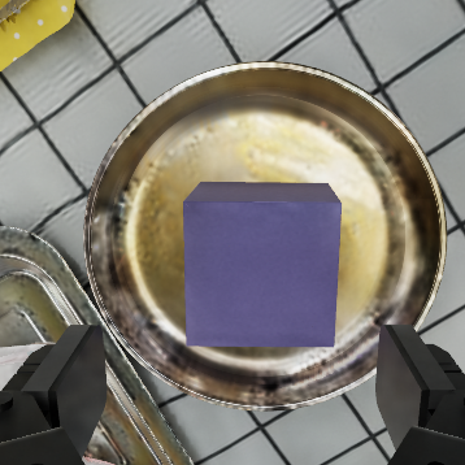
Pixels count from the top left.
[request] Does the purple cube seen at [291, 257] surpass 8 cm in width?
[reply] No.
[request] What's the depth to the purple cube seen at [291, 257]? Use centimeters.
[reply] 20.7 cm.
